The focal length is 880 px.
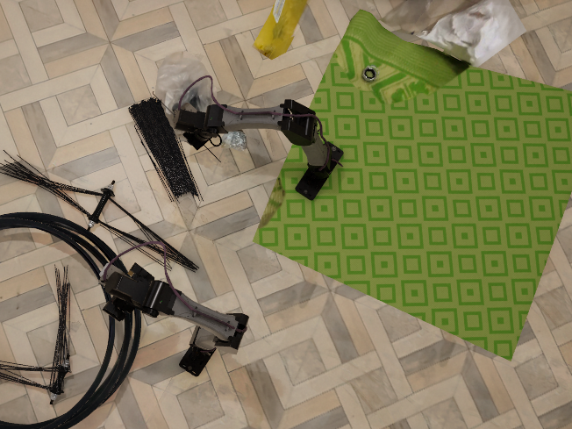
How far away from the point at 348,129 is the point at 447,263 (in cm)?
53.9

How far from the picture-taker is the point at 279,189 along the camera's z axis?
9.211 ft

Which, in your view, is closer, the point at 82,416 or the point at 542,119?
the point at 82,416

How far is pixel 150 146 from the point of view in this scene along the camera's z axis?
9.061 ft

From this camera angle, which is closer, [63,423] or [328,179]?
[63,423]

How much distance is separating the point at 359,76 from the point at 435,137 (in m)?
0.32

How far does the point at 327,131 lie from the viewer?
2.88m

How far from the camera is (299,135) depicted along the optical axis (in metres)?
2.42

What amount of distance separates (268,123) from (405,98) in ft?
2.34

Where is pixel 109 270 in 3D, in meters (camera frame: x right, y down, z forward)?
(-0.454, 0.144, 2.248)

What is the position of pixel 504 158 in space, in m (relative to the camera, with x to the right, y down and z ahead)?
(0.727, -0.188, 2.973)

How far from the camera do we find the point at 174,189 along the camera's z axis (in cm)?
273.8

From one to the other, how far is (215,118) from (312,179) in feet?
1.51

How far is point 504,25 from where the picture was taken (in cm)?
307.6

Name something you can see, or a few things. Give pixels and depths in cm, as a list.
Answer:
- white crumpled sheet (498, 23): 309.2 cm
- green patterned rectangle (401, 200): 287.0 cm

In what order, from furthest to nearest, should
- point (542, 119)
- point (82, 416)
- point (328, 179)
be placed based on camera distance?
1. point (542, 119)
2. point (328, 179)
3. point (82, 416)

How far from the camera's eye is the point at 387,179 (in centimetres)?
287.9

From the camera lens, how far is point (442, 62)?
9.904ft
